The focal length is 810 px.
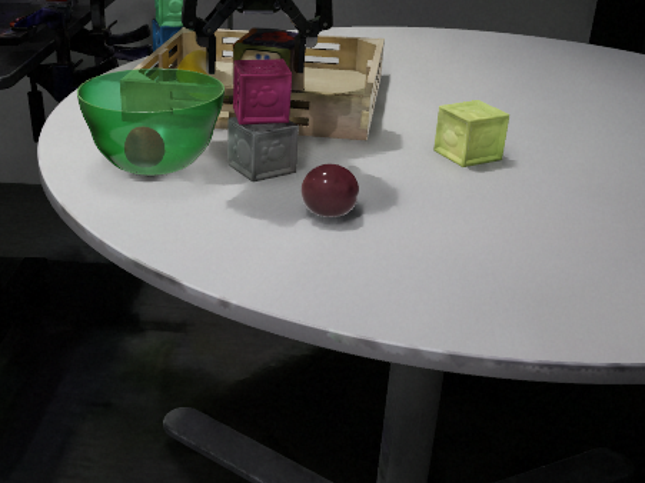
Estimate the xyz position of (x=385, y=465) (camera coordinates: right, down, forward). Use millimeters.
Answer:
(91, 338, 1253)

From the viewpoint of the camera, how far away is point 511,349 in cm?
59.6

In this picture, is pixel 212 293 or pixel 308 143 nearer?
pixel 212 293

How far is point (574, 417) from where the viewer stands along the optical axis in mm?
1702

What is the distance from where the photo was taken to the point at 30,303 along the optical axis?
1.909 metres

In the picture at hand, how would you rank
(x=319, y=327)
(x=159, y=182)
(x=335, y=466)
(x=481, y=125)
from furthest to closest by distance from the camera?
(x=335, y=466), (x=481, y=125), (x=159, y=182), (x=319, y=327)

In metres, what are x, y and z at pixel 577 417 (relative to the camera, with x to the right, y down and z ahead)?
(0.503, 0.353, 1.703)

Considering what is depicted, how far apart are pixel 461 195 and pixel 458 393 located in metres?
0.994

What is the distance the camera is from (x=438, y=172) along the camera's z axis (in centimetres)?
87.9

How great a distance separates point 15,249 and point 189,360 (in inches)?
28.29

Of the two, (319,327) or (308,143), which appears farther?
(308,143)

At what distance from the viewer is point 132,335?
72.66 inches

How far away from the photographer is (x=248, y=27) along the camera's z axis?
228.6 centimetres

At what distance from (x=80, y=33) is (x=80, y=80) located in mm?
247

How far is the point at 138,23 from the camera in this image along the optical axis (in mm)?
2281

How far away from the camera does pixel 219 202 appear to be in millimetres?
785

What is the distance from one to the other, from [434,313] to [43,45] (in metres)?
0.849
